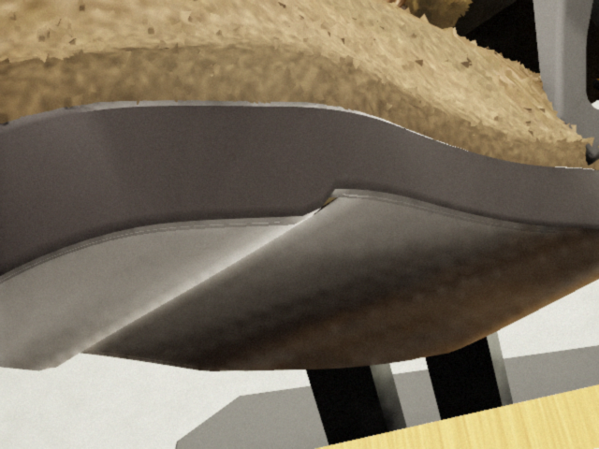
How far is pixel [505, 447] from me, looking through this camera? Measure in centimetres. Number only.
=> 81.4
So how far away from us is pixel [82, 186] in this picture? Measure in centimetres. Number only.
=> 27.2
Please compute the straight-line distance between pixel [246, 439] and pixel [505, 447]. Measure in centimetres. Number only.
=> 88.3
Is pixel [447, 87] in excess of 80 cm from the lens?
=> no
Tell me the distance from the viewpoint to pixel [367, 296]. Measure in centimetres. Number only.
=> 36.3
how far away is pixel [74, 448] from the camera in this shot
Measure in centimetres. Number only.
=> 213.6
Calculate the distance from pixel [449, 56] to pixel [447, 87]. Measure in centimetres. Number only.
=> 1.4
